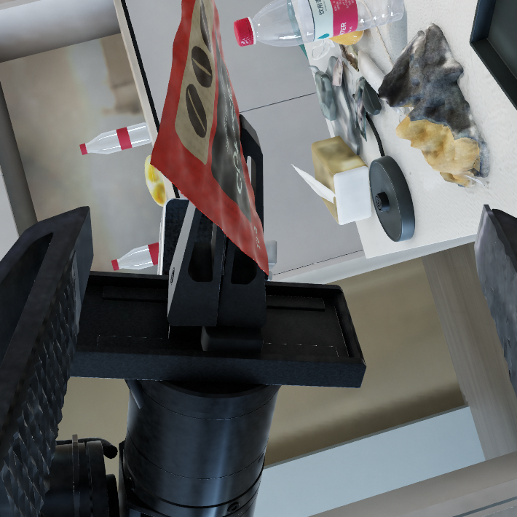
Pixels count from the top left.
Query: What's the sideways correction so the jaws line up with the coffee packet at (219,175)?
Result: 1.1 centimeters to the left
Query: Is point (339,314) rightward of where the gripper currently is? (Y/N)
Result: Y
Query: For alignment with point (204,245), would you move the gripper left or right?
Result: left
